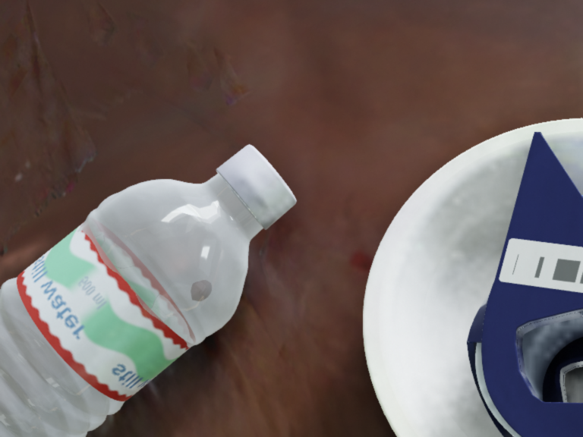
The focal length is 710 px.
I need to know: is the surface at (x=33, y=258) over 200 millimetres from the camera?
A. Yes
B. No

A. Yes

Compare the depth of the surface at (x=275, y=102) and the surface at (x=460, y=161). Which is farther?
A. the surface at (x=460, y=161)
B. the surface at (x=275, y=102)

B. the surface at (x=275, y=102)

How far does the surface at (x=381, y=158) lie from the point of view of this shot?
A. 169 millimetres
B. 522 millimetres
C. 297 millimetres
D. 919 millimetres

C. 297 millimetres

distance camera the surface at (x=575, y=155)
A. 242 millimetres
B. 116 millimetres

A. 242 millimetres

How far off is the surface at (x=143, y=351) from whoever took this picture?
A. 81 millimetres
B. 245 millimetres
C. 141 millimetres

B. 245 millimetres

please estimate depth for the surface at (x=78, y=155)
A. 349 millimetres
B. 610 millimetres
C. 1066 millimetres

A. 349 millimetres

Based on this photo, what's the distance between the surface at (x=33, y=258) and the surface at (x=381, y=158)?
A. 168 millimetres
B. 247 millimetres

A. 168 millimetres

